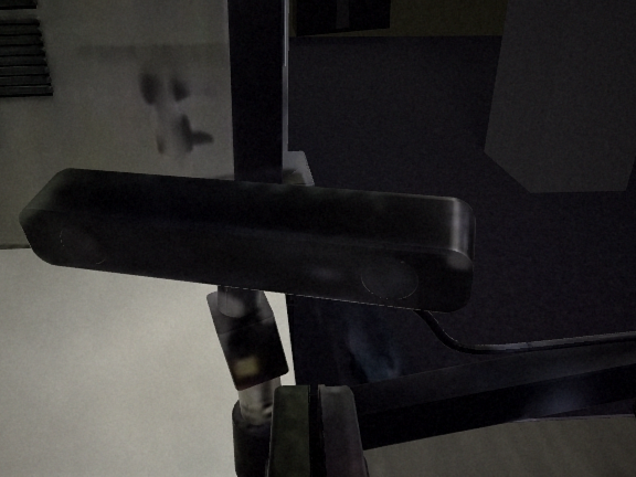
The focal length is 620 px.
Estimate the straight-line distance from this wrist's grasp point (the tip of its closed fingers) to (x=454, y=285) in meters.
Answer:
0.099

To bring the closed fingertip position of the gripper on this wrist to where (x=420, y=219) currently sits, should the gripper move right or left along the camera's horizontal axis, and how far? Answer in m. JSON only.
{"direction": "right", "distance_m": 0.036}

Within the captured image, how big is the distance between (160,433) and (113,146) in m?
0.377

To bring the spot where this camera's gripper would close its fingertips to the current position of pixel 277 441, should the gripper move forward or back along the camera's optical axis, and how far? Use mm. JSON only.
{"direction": "back", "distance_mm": 22}

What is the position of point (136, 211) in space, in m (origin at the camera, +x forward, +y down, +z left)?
(0.228, -0.010, 0.068)

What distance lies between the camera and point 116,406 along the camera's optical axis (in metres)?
0.548

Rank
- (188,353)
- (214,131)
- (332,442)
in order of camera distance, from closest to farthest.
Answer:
(332,442), (188,353), (214,131)

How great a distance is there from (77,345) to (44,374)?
0.161 ft

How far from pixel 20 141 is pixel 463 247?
67.4 centimetres

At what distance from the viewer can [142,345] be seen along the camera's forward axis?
62.6cm

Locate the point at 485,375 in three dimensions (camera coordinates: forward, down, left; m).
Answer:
(0.298, 0.066, -0.080)

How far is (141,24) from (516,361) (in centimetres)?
56.9

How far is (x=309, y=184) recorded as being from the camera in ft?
3.050

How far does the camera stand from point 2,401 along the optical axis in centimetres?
54.9

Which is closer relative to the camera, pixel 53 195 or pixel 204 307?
pixel 53 195

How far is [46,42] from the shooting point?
68.3cm

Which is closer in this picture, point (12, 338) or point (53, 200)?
point (53, 200)

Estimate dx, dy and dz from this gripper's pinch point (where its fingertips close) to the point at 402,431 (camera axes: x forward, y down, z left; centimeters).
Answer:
(16.9, 5.3, -4.1)

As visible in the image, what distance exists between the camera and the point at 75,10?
672 millimetres

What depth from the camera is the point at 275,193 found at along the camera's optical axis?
23.1 centimetres

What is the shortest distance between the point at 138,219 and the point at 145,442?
34.8 cm

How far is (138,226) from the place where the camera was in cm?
22.5

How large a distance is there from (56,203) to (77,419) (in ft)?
1.184

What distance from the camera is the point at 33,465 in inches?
19.19

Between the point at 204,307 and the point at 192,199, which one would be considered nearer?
the point at 192,199

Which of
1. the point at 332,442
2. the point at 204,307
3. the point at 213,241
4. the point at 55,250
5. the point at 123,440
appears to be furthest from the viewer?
the point at 204,307

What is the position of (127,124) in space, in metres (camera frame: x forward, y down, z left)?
(0.738, -0.138, 0.230)
